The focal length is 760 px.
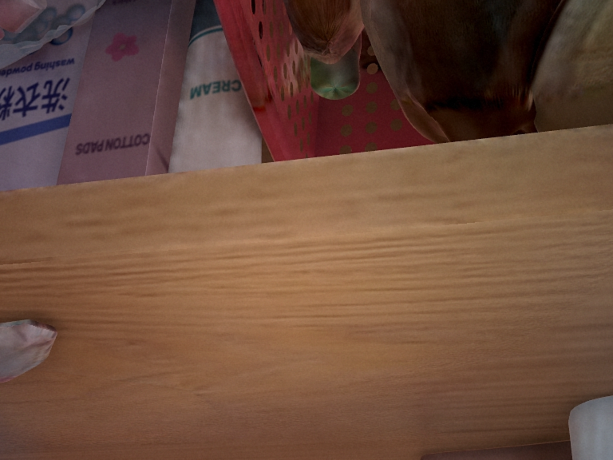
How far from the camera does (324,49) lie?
303 millimetres

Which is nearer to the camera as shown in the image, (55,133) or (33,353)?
(33,353)

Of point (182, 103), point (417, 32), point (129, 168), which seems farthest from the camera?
point (182, 103)

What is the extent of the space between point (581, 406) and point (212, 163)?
0.197 metres

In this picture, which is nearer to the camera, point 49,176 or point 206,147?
point 206,147

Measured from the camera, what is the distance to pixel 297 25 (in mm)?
311

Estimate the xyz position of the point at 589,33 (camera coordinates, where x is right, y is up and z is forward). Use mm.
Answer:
(77, 53, 205)

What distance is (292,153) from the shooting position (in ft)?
1.288

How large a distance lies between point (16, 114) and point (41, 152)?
35mm

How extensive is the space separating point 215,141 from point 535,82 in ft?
0.608

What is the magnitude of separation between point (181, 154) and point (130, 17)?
100 millimetres

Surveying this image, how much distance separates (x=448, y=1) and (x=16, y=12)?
271 mm

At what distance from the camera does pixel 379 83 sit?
0.466 metres

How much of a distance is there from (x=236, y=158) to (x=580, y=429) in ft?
0.636

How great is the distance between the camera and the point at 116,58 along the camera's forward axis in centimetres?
40.7

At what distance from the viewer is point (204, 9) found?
412 mm

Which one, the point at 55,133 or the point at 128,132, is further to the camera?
the point at 55,133

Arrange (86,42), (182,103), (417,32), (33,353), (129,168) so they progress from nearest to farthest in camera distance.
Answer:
1. (33,353)
2. (417,32)
3. (129,168)
4. (182,103)
5. (86,42)

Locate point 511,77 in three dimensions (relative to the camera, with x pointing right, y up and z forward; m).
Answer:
(0.061, 0.045, 0.225)

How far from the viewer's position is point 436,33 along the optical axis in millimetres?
234

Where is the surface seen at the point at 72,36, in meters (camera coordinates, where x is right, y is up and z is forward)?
(-0.137, 0.113, 0.443)

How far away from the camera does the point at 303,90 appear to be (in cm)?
43.0

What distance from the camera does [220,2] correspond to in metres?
0.292
